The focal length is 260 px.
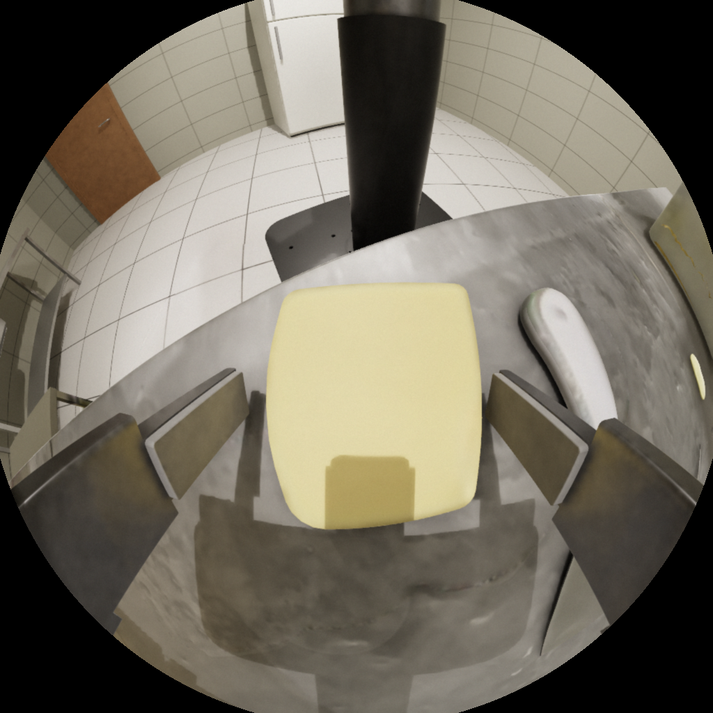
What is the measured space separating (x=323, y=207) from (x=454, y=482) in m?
0.867

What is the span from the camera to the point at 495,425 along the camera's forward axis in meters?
0.077

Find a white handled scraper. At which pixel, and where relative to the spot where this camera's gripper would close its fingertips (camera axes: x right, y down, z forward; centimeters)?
(584, 400), offset (10.6, 0.7, 0.1)

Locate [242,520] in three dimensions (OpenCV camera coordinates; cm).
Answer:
(-5.0, 7.2, 8.9)

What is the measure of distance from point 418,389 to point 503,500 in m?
0.069

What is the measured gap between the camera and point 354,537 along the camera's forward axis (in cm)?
8.7

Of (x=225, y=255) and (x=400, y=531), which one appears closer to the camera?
(x=400, y=531)

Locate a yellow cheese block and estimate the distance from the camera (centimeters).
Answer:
(395, 425), 8.0 centimeters

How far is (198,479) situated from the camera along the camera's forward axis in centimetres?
9.5

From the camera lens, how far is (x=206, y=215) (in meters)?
1.359

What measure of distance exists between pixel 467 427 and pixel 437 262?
91 millimetres

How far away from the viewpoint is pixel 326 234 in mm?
695

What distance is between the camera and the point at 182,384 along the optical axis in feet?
0.362

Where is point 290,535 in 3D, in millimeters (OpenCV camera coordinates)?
(-28, 75, 87)

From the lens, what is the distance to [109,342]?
42.29 inches

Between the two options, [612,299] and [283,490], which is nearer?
[283,490]

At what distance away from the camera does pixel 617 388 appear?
10.0 centimetres

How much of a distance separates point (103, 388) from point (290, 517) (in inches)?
67.85

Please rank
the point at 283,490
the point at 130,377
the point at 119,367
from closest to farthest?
the point at 283,490
the point at 130,377
the point at 119,367
